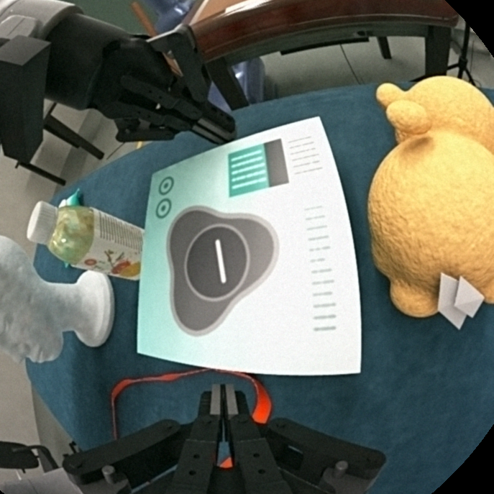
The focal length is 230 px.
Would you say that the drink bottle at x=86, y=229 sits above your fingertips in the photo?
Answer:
yes
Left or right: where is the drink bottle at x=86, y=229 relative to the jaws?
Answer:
left
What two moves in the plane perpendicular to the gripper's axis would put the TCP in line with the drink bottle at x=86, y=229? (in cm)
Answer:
13.2 cm left / 12.1 cm up
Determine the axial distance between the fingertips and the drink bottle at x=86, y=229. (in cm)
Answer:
6.5 cm
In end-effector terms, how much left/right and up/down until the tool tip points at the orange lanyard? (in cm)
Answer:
3.8 cm right / 6.6 cm down
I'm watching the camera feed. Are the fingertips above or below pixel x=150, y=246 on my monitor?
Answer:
below
